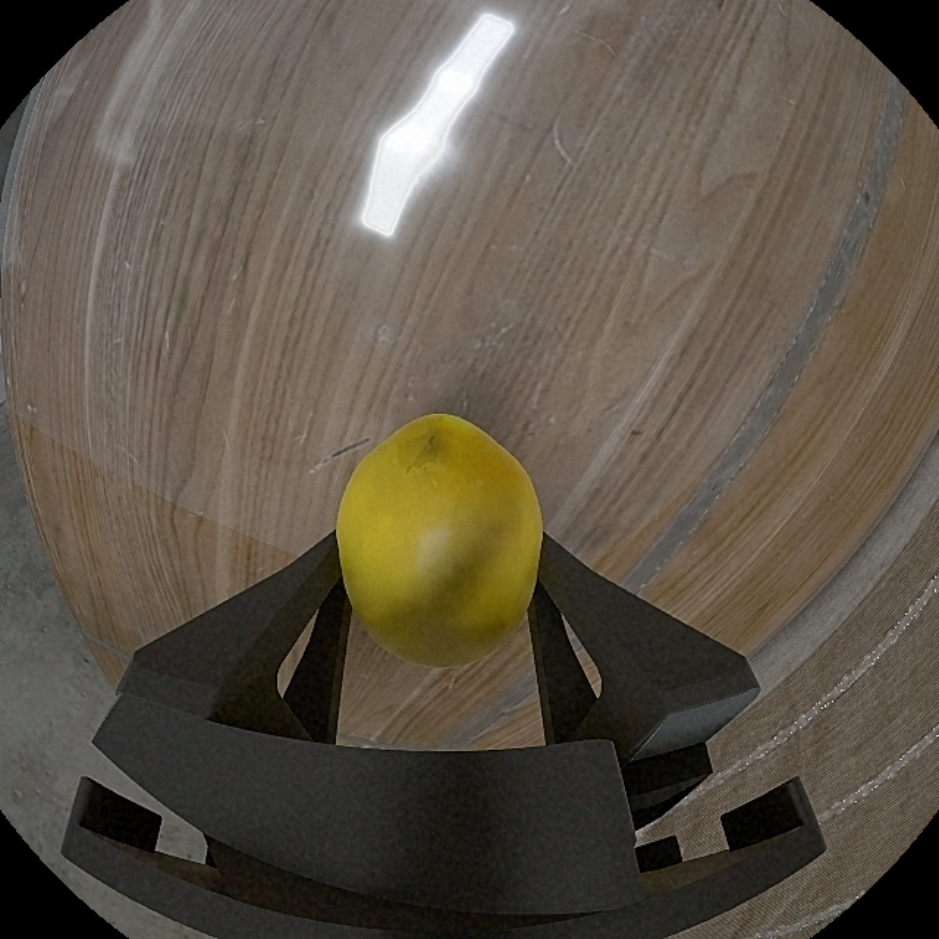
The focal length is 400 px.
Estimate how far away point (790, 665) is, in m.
0.290
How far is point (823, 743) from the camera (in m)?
0.208
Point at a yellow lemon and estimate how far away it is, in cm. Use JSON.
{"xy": [423, 572], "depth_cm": 8.0}
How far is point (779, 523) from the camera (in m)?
0.228
